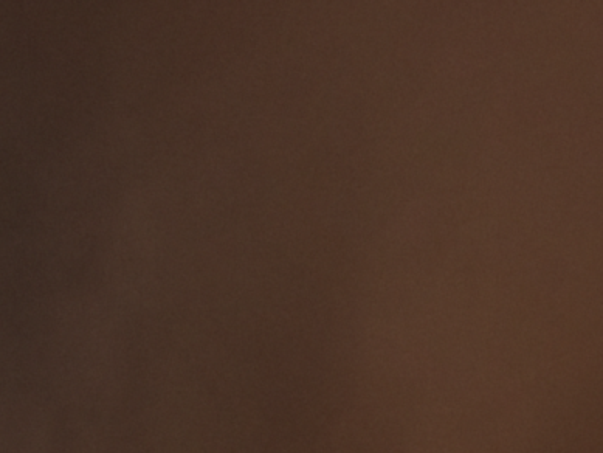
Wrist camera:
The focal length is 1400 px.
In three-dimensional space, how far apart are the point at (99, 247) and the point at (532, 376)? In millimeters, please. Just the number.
71

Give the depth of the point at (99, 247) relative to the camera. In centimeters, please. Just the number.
22.3

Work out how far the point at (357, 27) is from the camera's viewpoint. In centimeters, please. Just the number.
21.8

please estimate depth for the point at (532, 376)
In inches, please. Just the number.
8.4

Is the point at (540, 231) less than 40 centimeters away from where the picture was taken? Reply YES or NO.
YES

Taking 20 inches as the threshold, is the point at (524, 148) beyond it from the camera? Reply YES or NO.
NO

